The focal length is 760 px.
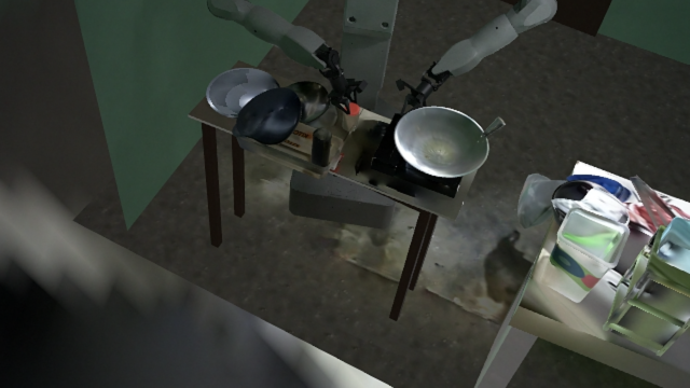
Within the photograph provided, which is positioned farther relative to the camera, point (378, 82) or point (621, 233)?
point (378, 82)

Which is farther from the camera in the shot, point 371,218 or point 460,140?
point 371,218

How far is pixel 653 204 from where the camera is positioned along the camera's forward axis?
9.005 feet

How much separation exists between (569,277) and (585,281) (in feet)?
0.177

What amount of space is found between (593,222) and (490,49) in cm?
77.0

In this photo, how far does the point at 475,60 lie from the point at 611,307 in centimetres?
100.6

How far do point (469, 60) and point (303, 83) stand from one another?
0.644 metres

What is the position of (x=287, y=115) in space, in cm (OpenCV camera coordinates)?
(-21.0, -28.4, 275.1)

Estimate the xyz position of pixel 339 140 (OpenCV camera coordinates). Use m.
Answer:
(-0.021, -0.192, 2.720)

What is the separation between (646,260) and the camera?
2.357 meters

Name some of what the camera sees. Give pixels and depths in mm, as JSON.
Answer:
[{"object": "green rack", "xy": [651, 326], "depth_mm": 2316}, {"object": "translucent plastic container", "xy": [582, 255], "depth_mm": 2303}, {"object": "silver wok", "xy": [435, 148], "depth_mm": 2740}]

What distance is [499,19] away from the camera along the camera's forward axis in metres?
2.743

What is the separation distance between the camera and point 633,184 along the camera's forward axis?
277.7 cm

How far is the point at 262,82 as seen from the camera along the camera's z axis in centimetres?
296.8

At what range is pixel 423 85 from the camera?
9.262 feet

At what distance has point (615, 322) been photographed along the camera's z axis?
2.388 m

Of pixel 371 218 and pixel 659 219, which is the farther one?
pixel 371 218

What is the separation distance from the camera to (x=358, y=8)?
8.768 feet
